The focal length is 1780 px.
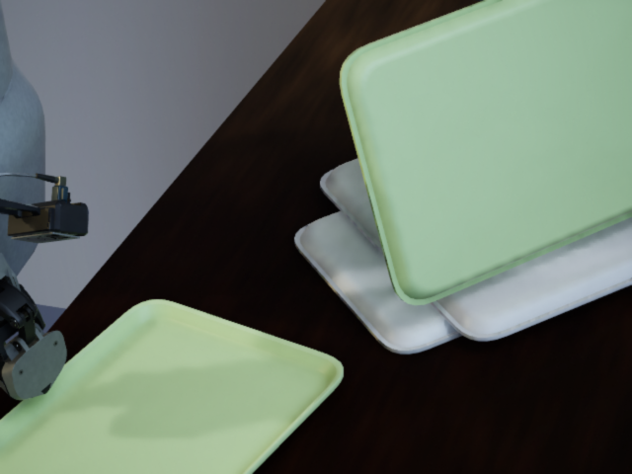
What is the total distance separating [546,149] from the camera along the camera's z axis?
4.617 ft

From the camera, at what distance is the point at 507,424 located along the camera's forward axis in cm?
135.1

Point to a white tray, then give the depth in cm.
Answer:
[410, 328], 144.0 cm

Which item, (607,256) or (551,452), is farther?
(607,256)

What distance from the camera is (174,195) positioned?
5.512 ft

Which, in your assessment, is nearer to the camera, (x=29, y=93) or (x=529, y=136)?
(x=529, y=136)

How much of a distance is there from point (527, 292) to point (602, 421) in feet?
0.458

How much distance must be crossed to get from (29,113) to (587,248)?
1.651 ft

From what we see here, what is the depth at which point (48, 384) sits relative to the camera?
1406 mm

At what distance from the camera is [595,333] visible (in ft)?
4.685

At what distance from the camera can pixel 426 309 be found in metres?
1.457

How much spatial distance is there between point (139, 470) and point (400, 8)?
75.2cm

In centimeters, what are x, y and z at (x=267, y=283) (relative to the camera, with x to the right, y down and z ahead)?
(-4.2, 4.1, 154.2)

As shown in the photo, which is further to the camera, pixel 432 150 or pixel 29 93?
pixel 29 93

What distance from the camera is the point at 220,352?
1.467 metres

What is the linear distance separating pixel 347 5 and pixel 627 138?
59.1 cm

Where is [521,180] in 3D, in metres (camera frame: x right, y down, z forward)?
(0.163, -0.045, 1.406)

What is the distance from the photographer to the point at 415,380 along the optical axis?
1408 mm
